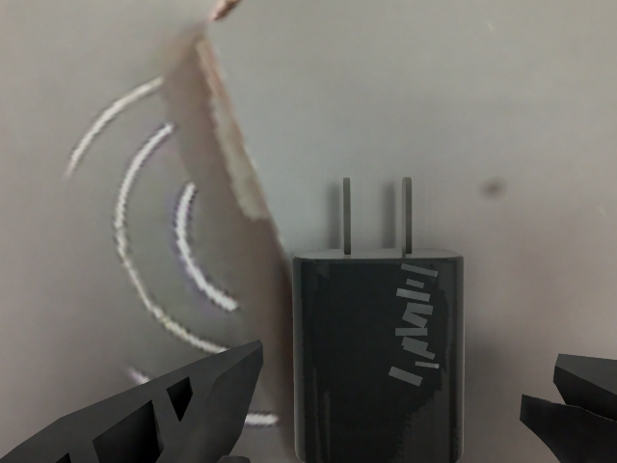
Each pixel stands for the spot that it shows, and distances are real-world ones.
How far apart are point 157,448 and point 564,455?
0.062 metres

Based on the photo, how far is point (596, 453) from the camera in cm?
7.4

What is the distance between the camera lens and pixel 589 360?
0.086 metres

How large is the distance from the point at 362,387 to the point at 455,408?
2.0cm

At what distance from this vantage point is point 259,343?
0.318ft

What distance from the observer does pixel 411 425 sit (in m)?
0.104

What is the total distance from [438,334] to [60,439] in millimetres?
67

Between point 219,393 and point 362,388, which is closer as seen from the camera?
point 219,393

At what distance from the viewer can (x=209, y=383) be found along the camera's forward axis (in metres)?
0.079

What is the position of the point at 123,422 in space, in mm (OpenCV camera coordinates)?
(-23, 24, 68)

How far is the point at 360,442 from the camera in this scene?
104mm

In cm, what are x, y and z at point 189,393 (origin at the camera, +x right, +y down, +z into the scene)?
(-1.8, 2.5, 8.2)

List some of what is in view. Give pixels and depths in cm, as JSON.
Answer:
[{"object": "black charger", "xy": [402, 357], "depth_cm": 10.3}]

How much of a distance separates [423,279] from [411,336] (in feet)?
0.038

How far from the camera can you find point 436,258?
10.2cm

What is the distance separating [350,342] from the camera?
103mm

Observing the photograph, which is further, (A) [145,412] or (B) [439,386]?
(B) [439,386]
